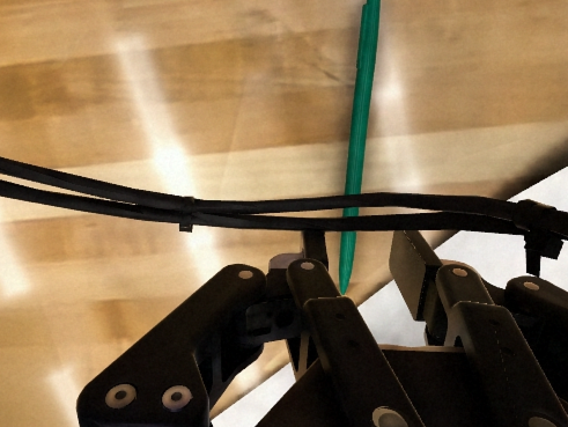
Operator: Of the green pen at x=355, y=132 and pixel x=333, y=335, which sits deeper in the scene?
Robot: The green pen at x=355, y=132
Operator: Of pixel x=389, y=124 and pixel x=65, y=325, which sits deeper in the scene?
Robot: Pixel x=65, y=325
Operator: Of pixel x=495, y=352 and pixel x=540, y=34, which sits deeper in the scene?
Robot: Pixel x=540, y=34
Operator: Depth of pixel x=344, y=284 from the viewer?
Robot: About 215 mm
Operator: How far are pixel x=193, y=102 and the green pen at x=355, y=132 from each other?
Robot: About 81 mm
Operator: From the camera, how far is pixel x=193, y=102?
Robot: About 197 mm
Operator: What's the straight distance from pixel x=540, y=34 over to pixel x=344, y=284?
Robot: About 151 mm
